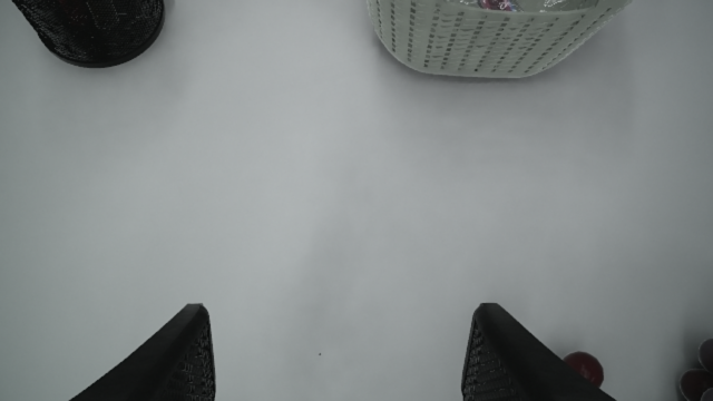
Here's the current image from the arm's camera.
### Would you say the pale green basket at pixel (510, 42) sits under 200 millimetres away from the camera?
no

### How far is the spot at (677, 58) from where the picture was taken (mm)?
377 millimetres

### What is the true 3D distance from the pale green basket at pixel (510, 42) to the spot at (472, 71) (mm)?
41 millimetres

### What distance separates the spot at (275, 382) from the camera (mm)?
287 millimetres

